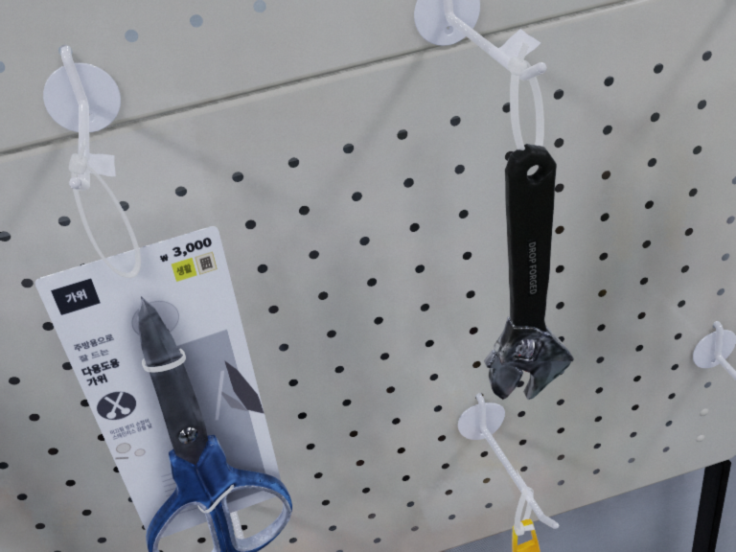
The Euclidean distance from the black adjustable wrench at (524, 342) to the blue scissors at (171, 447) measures 181 millimeters.
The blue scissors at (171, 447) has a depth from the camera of 407 millimeters.
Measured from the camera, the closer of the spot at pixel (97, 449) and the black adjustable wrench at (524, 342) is the black adjustable wrench at (524, 342).
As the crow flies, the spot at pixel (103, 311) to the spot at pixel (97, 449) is 179 millimeters.
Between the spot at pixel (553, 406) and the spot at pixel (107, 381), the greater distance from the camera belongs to the spot at pixel (553, 406).
